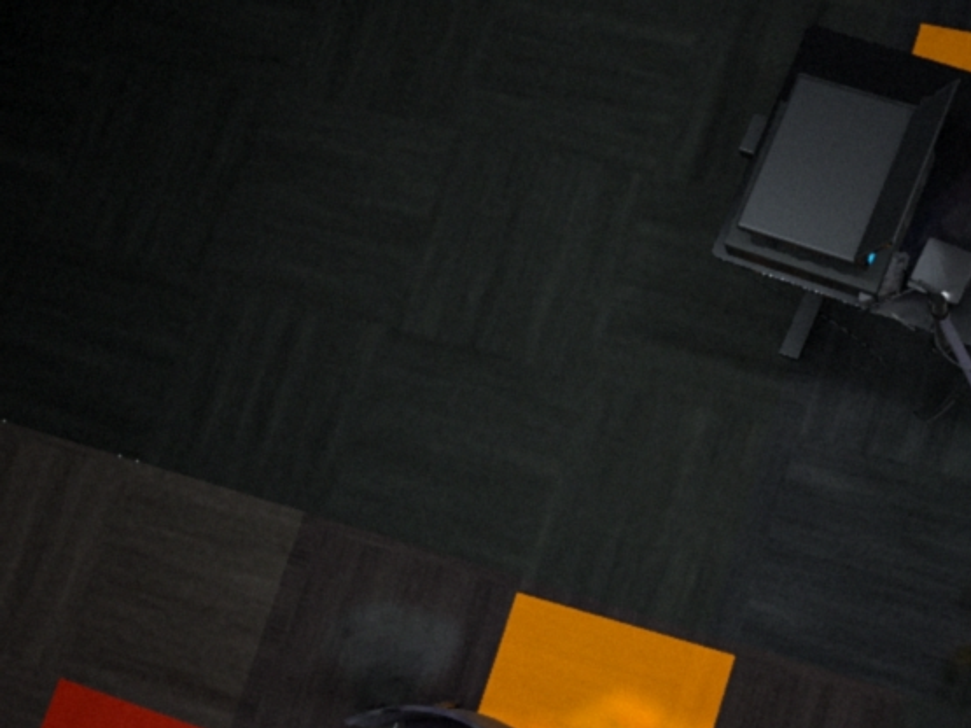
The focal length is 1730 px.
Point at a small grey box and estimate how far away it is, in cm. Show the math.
Location: (938, 256)
Endpoints: (918, 258), (970, 282)
Apparent span = sqrt((970 - 918)^2 + (282 - 258)^2) = 57 px
Actual span ≈ 12.4 cm
Depth = focal length * actual span / apparent span = 1730 * 12.4 / 57 = 376.4 cm
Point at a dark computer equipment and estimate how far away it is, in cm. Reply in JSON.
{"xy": [870, 154], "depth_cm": 371.9}
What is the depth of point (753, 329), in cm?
469.3
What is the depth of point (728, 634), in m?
4.515
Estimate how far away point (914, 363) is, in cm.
456.8
